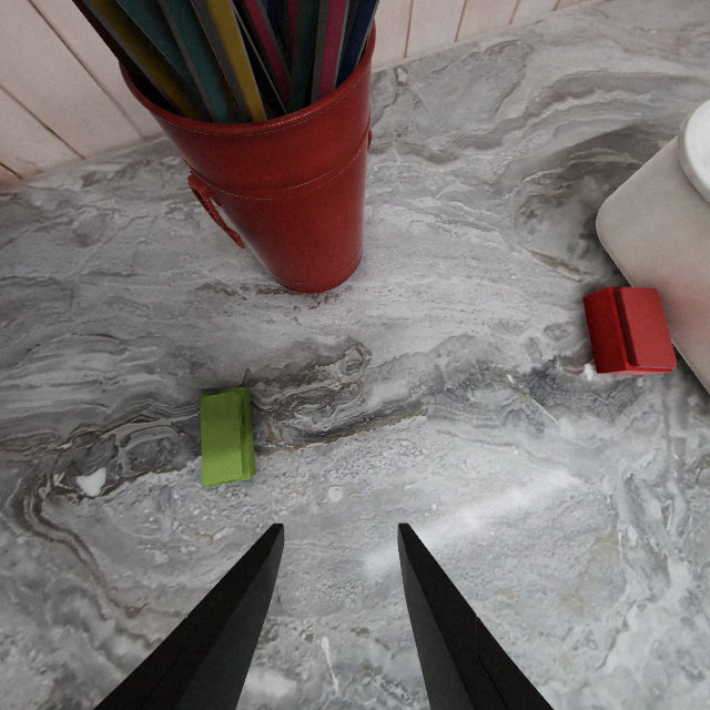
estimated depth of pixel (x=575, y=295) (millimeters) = 179
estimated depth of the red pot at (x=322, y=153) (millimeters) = 85
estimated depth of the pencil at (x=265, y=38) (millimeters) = 87
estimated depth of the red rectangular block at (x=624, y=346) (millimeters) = 151
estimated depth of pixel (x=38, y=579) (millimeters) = 146
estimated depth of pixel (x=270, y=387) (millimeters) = 168
